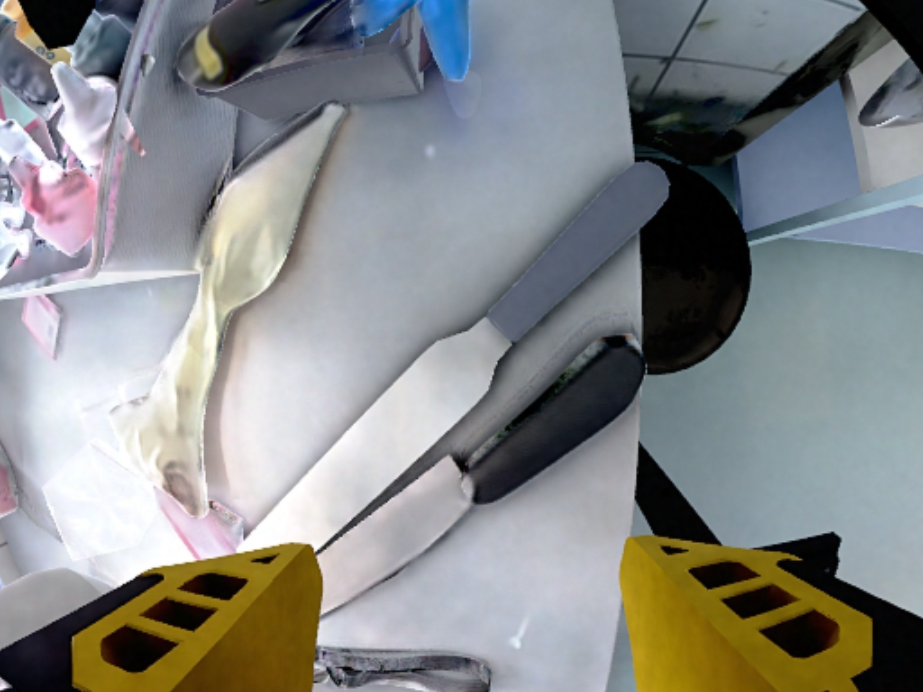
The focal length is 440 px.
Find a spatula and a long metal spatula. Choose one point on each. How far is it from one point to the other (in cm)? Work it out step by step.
Spatula: pixel (608, 390), depth ≈ 21.7 cm
Long metal spatula: pixel (462, 375), depth ≈ 23.2 cm
Offset in the image plane ≈ 7.5 cm
Depth offset = 23.2 − 21.7 = 1.5 cm
Distance = √(offset in the image plane² + depth offset²) = √(7.5² + 1.5²) = 7.6 cm
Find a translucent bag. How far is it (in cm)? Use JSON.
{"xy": [89, 507], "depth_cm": 20.7}
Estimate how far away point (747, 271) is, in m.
0.461
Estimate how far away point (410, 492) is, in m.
0.242
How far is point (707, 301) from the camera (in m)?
0.508
